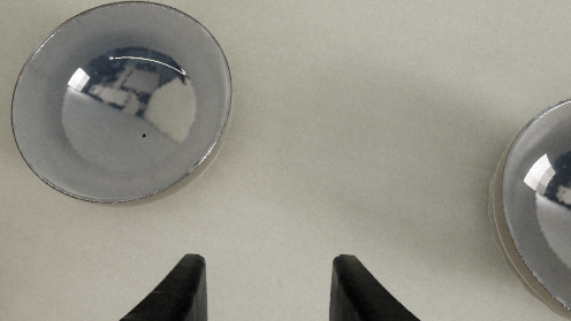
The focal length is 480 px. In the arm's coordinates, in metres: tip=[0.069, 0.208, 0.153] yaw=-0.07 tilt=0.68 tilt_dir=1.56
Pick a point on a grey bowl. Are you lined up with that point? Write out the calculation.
Grey bowl: pixel (120, 66)
Spot straight below the gripper: (278, 311)
Error right in the picture ≈ -0.118 m
Error up in the picture ≈ 0.174 m
Picture right, in the arm's axes = (cos(yaw), sin(yaw)) = (cos(-0.07), sin(-0.07)) = (0.998, -0.070)
Picture up, in the arm's axes = (-sin(yaw), cos(yaw)) = (0.070, 0.998)
Move = error right × picture right + error up × picture up = -0.118 × (0.998, -0.070) + 0.174 × (0.070, 0.998) = (-0.106, 0.182) m
New position = tip + move = (0.069, 0.208) + (-0.106, 0.182) = (-0.037, 0.390) m
Length of the move = √((-0.106)² + 0.182²) = 0.211 m
Lined up (within 0.02 m)? 0.211 ≥ 0.02, so no
